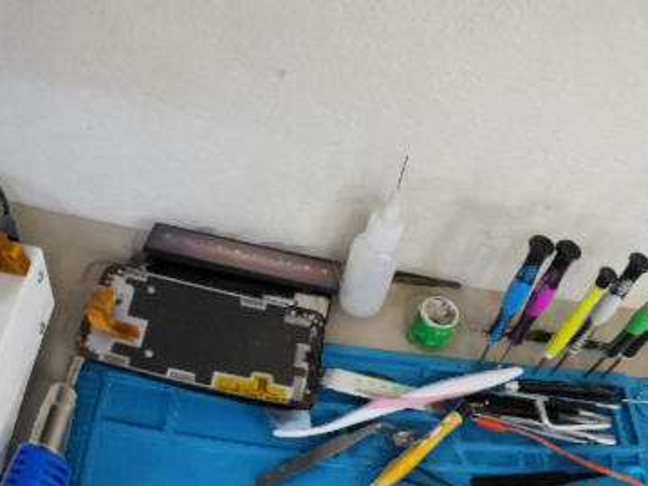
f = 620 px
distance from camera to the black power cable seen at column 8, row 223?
0.393 metres
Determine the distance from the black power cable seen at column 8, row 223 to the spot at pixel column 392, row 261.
0.269 metres
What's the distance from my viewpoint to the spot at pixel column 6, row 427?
0.336 metres
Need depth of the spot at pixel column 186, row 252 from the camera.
0.456 metres
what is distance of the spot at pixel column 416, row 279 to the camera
0.497 metres
